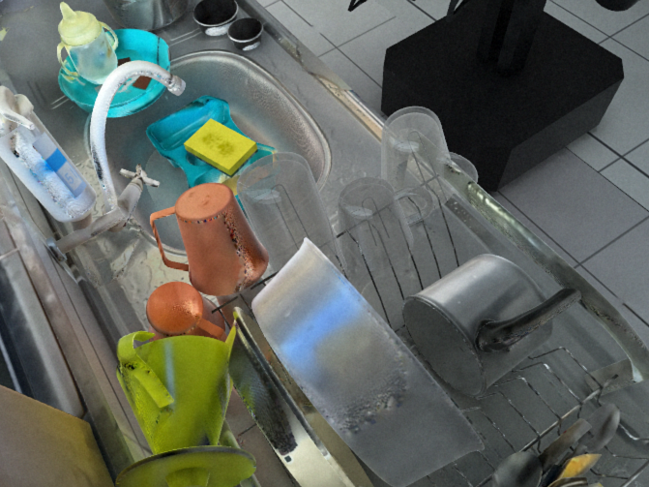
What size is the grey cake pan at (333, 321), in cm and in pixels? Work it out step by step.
True span ≈ 19.2 cm
Opposite edges: (275, 276), (438, 468)
Span in the image = sqrt((438 - 275)^2 + (468 - 276)^2) = 252 px
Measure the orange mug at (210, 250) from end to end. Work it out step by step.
True span ≈ 10.7 cm
Opposite edges: (179, 196), (235, 292)
Span in the image = sqrt((235 - 179)^2 + (292 - 196)^2) = 111 px
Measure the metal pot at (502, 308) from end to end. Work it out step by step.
True span ≈ 11.5 cm
Opposite edges: (455, 269), (527, 356)
Span in the image = sqrt((527 - 455)^2 + (356 - 269)^2) = 113 px
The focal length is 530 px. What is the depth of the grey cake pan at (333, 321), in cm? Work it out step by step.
Distance = focal length * true span / span in the image = 530 * 19.2 / 252 = 40.4 cm
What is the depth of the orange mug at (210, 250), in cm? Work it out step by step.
Distance = focal length * true span / span in the image = 530 * 10.7 / 111 = 51.1 cm
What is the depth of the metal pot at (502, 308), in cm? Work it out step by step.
Distance = focal length * true span / span in the image = 530 * 11.5 / 113 = 53.9 cm
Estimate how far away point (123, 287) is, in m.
0.743
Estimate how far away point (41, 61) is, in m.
1.008
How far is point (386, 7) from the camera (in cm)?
237.7
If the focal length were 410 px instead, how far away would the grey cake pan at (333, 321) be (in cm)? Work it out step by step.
Distance = focal length * true span / span in the image = 410 * 19.2 / 252 = 31.2 cm
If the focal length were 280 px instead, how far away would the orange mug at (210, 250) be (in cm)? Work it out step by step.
Distance = focal length * true span / span in the image = 280 * 10.7 / 111 = 27.0 cm
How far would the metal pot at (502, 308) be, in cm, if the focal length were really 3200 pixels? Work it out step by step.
Distance = focal length * true span / span in the image = 3200 * 11.5 / 113 = 325.7 cm
